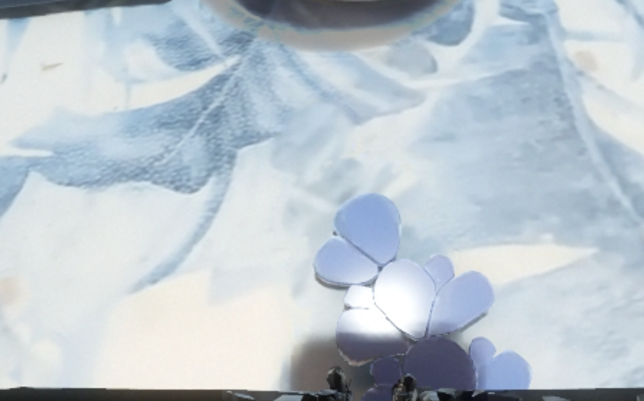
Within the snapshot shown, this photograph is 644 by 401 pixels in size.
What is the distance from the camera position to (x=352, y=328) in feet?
0.416

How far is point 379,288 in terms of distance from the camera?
0.131 meters

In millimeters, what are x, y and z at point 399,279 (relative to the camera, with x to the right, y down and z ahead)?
(20, 21, 131)

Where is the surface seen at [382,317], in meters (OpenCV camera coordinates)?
(0.015, 0.029, 0.127)

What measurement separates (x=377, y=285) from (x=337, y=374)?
0.068 meters

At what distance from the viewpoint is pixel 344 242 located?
0.137m

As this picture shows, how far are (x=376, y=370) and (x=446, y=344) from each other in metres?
0.018

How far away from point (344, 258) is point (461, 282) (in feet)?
0.101

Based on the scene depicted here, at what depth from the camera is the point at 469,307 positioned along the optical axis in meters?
0.127

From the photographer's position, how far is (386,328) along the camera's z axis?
0.126m

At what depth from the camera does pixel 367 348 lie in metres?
0.125

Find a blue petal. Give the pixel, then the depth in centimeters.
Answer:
(342, 272), 13.3 centimeters

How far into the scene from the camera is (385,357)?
0.123m

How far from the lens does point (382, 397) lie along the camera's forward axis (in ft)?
0.392
